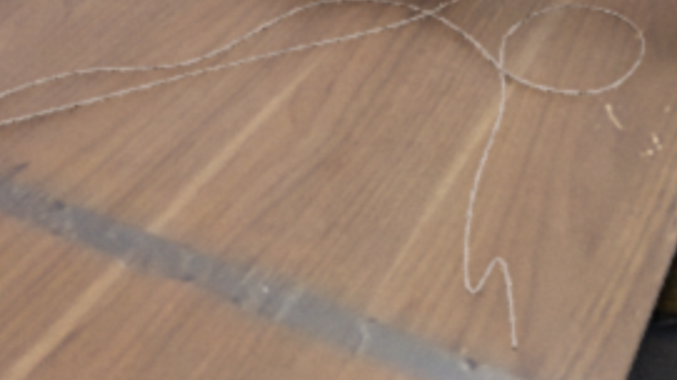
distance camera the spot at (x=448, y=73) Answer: Roughly 0.542 metres.
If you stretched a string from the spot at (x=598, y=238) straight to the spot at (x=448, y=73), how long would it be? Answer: Roughly 0.144 metres.
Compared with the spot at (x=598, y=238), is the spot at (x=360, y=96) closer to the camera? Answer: Nope.
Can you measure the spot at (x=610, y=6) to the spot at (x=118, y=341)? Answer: Roughly 0.359 metres.
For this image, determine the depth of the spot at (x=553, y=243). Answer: Roughly 0.442 metres.
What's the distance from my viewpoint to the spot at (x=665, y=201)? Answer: Roughly 0.461 metres.
